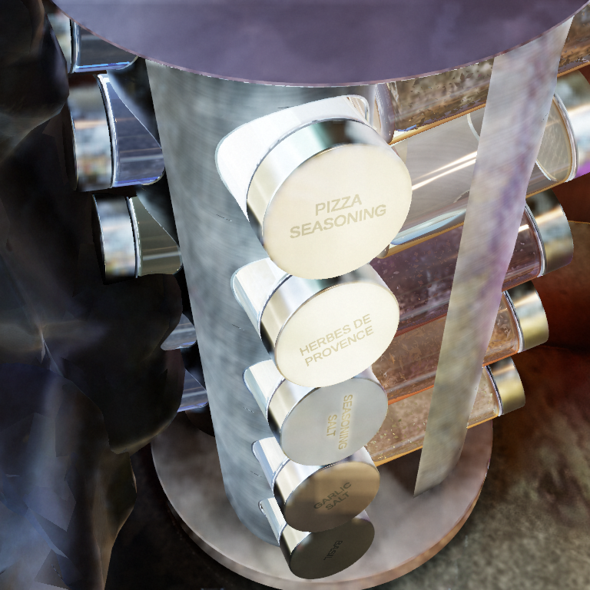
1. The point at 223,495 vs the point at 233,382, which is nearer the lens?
The point at 233,382
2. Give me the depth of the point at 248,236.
10.9 inches
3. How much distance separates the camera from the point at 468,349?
15.1 inches
